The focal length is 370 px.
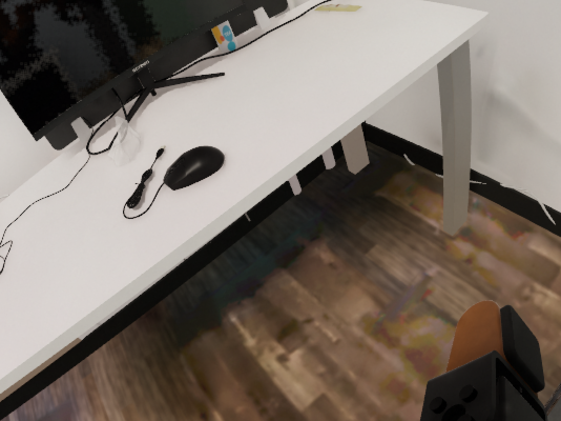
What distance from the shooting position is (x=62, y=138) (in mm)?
859

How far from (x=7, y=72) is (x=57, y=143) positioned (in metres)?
0.265

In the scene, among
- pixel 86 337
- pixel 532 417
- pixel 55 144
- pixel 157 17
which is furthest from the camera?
pixel 86 337

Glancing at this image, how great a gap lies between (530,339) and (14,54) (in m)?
0.909

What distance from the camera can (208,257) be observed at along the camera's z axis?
4.885 ft

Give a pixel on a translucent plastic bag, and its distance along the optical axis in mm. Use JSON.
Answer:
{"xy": [127, 148], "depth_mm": 716}

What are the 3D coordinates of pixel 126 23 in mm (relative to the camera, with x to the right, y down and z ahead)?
(-353, -414, 719)

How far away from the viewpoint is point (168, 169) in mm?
617

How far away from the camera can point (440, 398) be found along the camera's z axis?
74 mm

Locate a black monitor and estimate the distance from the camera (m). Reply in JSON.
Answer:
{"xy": [64, 41], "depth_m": 0.662}

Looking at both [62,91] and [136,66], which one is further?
[136,66]

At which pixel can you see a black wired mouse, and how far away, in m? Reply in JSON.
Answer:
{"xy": [187, 163], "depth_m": 0.589}

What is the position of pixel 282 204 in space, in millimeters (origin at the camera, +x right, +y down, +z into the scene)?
(7, -25, 1597)

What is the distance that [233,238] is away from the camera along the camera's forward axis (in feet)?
4.993

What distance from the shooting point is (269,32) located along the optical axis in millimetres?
972

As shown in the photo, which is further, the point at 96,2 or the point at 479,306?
the point at 96,2

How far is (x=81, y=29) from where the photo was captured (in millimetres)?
670

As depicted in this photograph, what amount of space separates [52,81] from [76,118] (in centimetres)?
17.3

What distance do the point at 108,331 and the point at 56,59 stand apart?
108.7 centimetres

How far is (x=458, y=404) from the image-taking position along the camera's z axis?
0.230 ft
